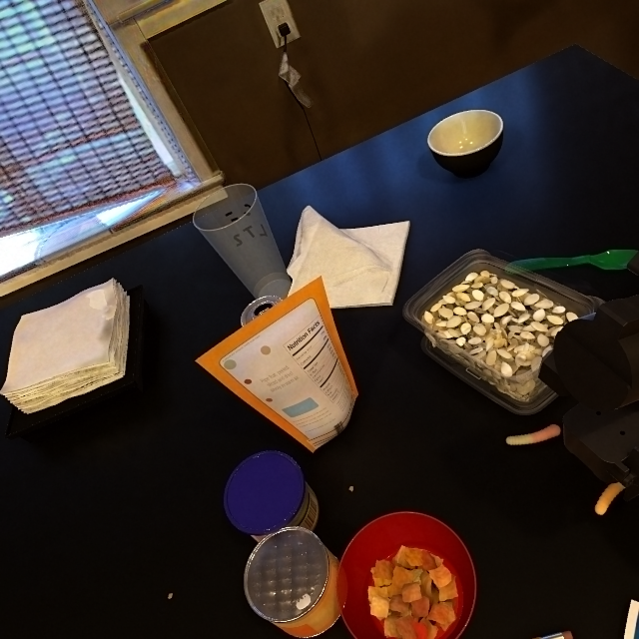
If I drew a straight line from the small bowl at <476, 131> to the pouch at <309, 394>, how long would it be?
approx 21.5 inches

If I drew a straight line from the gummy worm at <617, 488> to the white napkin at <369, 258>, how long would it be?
approx 17.5 inches

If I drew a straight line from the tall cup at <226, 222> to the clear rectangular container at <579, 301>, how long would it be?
approx 18.6 inches

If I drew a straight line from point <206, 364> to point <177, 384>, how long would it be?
approx 10.8 inches

